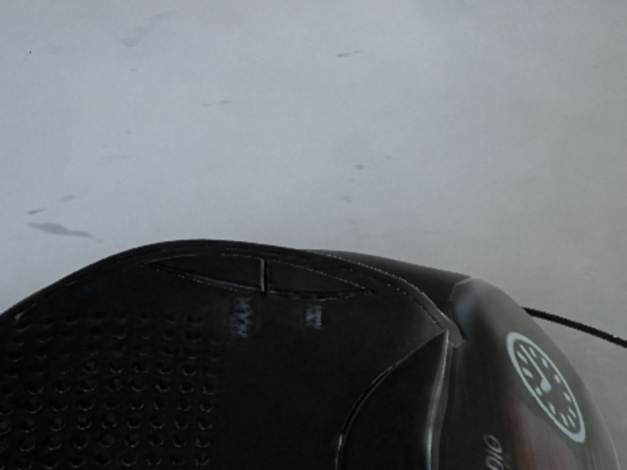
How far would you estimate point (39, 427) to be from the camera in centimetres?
21.9

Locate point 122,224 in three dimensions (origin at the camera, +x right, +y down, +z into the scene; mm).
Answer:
(-37, -2, 352)

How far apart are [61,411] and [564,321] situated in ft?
0.351

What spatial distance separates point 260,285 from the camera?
0.788 feet

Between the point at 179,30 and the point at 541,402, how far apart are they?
19.5 centimetres

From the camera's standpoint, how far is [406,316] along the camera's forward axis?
0.790ft

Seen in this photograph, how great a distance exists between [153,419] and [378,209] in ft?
0.473

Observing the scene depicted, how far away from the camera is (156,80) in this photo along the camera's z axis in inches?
15.79

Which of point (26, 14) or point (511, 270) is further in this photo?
point (26, 14)

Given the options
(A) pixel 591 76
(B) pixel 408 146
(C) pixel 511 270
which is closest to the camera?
(C) pixel 511 270

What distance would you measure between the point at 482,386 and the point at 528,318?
36 millimetres

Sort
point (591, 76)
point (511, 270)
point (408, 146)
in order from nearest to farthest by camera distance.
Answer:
1. point (511, 270)
2. point (408, 146)
3. point (591, 76)

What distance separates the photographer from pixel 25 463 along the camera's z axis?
21.5 centimetres

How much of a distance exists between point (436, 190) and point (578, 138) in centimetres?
3.8

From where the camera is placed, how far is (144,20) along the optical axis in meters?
0.426

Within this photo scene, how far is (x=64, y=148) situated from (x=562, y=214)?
4.11 inches

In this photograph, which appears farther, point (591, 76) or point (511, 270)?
point (591, 76)

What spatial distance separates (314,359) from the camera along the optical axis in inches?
9.02

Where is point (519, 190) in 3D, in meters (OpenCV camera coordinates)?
(0.042, -0.009, 0.363)

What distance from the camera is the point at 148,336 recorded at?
0.231 m

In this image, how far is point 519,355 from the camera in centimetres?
25.7

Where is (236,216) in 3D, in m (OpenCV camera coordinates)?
(-0.015, -0.004, 0.354)
